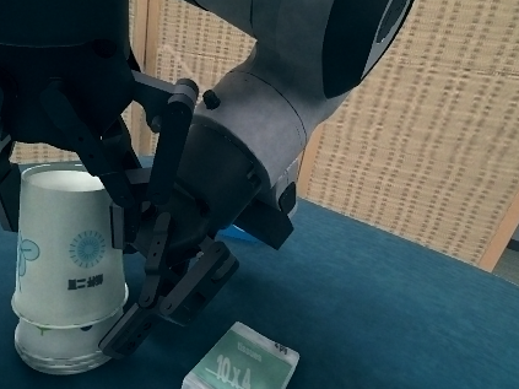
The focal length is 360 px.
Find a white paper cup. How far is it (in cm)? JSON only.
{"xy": [57, 199], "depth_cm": 19.3}
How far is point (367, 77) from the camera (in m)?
0.788
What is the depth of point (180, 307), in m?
0.227
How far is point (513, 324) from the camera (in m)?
0.389
